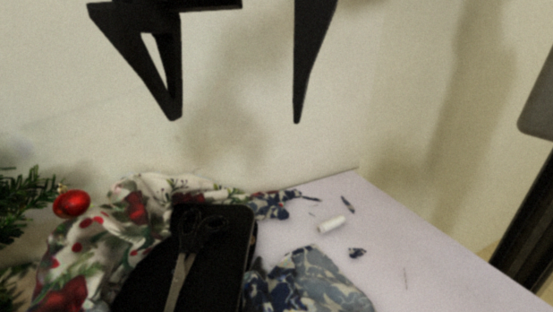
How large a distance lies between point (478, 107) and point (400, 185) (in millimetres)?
338

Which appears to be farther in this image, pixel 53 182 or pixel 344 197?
pixel 344 197

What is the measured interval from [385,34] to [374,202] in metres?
0.337

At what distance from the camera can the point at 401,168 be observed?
728 millimetres

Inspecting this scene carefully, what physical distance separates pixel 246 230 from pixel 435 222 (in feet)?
2.997

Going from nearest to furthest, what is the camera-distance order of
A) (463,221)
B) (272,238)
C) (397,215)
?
(272,238) < (397,215) < (463,221)

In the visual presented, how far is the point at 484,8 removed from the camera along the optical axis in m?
0.601

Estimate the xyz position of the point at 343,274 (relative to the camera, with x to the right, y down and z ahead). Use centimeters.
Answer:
(9.6, 17.0, 36.3)

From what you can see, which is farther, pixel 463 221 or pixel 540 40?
pixel 463 221

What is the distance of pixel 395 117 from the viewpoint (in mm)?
623

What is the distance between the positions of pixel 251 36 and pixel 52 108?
0.288 meters

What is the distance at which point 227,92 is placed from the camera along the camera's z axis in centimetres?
41.2

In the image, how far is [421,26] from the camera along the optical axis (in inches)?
21.12

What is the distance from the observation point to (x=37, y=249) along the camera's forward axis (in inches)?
15.05

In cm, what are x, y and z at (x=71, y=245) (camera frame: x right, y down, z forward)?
(-22.9, 9.9, 27.9)

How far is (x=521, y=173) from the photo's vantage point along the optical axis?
3.887ft

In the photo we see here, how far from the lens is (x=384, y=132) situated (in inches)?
24.73
